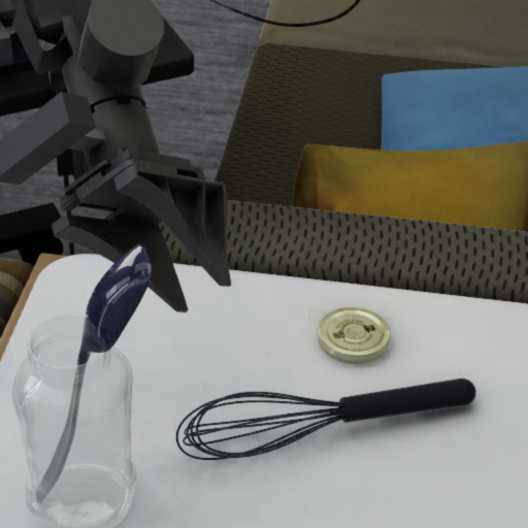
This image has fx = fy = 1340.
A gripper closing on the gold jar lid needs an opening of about 7 cm.
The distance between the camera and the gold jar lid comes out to 121 cm.
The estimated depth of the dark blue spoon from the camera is 92 cm.
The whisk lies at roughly 111 cm from the camera.
